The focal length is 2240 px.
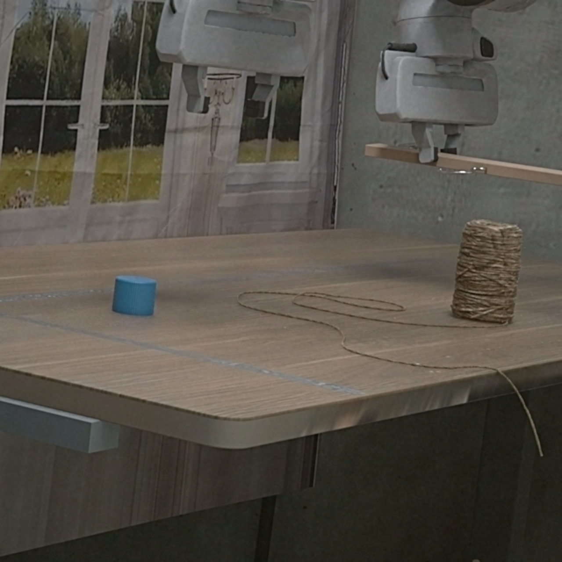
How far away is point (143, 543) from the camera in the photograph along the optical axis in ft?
11.565

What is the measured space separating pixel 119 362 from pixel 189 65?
1.267 ft

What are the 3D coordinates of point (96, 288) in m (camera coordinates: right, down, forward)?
(-0.194, 0.008, 2.364)

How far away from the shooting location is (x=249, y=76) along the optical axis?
9.969ft

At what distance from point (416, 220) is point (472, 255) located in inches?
34.00

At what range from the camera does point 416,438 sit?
3314 mm

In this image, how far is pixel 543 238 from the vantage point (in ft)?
10.466

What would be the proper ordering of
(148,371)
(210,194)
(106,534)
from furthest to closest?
(106,534)
(210,194)
(148,371)

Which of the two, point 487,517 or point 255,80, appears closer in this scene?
point 255,80

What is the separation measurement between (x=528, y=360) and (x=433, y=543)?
3.772ft

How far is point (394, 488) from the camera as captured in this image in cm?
333.7

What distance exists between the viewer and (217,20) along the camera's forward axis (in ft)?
7.154

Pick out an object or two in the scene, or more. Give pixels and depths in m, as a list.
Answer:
- light brown bar (409,154): 2.656 m
- loose thread (351,351): 2.122 m
- blue cap (127,302): 2.198 m

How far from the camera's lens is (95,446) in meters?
1.786

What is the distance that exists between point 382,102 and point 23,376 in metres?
0.862

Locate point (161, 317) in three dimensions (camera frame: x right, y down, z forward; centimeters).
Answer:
(-11.8, 3.6, 221.0)

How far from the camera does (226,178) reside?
3037 mm

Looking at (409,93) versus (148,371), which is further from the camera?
(409,93)
